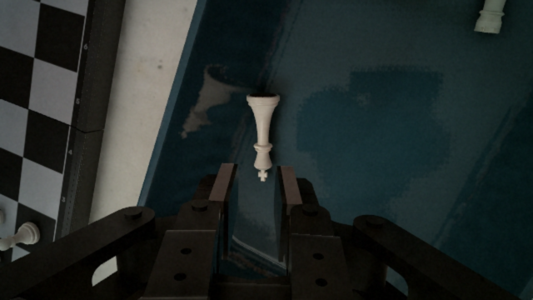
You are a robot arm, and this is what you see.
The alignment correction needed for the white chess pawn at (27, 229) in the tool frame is 165 mm left and 75 mm down.
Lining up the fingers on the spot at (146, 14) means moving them 71 mm left and 69 mm up.
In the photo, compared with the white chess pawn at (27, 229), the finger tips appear higher.
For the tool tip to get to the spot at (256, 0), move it 1 mm left, 75 mm up and 64 mm forward.
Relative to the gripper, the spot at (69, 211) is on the left.
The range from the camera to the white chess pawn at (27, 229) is 272 mm.
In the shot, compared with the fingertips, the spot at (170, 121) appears higher.
